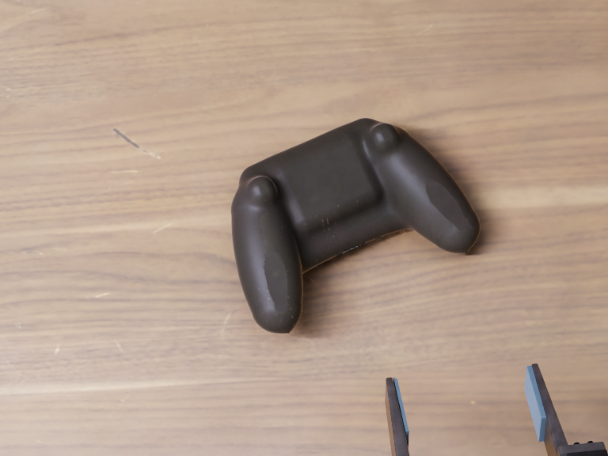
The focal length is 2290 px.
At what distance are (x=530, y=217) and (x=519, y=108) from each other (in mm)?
76

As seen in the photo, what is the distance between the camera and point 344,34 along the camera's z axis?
1.542 m

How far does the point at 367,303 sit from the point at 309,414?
0.082 metres

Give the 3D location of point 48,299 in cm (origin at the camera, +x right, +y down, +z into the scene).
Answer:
(-16.7, 4.7, 150.0)

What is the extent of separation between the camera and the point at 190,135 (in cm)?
152.7

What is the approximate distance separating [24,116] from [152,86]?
88 millimetres

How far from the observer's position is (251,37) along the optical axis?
1545 mm

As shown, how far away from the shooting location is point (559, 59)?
1530mm

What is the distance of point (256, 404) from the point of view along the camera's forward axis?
1.474 m

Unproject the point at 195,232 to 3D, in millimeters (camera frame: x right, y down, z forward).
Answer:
(-71, 3, 1508)

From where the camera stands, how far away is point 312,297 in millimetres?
1492

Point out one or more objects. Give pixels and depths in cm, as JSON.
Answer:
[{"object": "black game controller", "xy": [347, 199], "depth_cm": 146.6}]

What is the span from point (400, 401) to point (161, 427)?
0.648 ft

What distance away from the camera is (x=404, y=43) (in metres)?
1.538

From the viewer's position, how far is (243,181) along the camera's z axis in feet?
4.786
